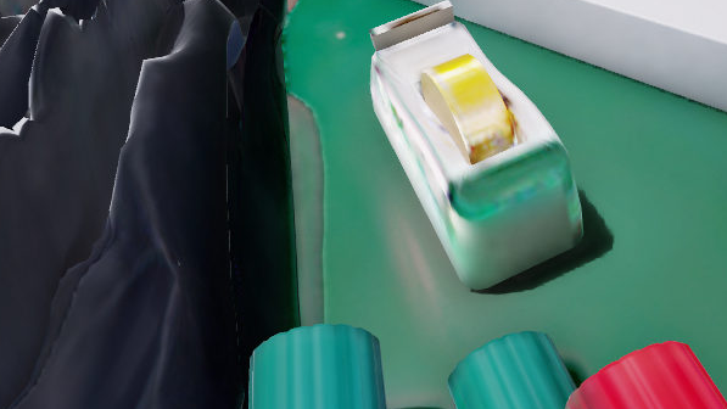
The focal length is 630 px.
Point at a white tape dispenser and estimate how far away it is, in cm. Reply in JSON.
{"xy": [493, 231], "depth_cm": 22.4}
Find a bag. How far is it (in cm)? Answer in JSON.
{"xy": [151, 287], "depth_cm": 18.6}
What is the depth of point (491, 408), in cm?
18.3
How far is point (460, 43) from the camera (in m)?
0.277
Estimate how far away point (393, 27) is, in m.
0.275
